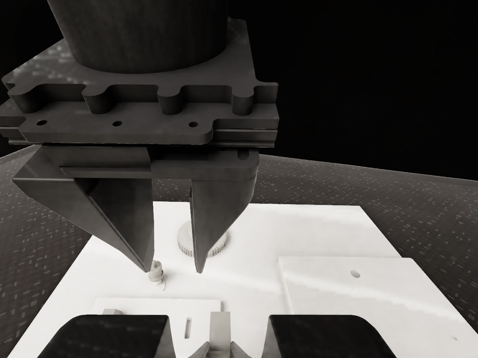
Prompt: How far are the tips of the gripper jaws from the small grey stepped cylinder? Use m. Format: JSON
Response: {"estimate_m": 0.113}

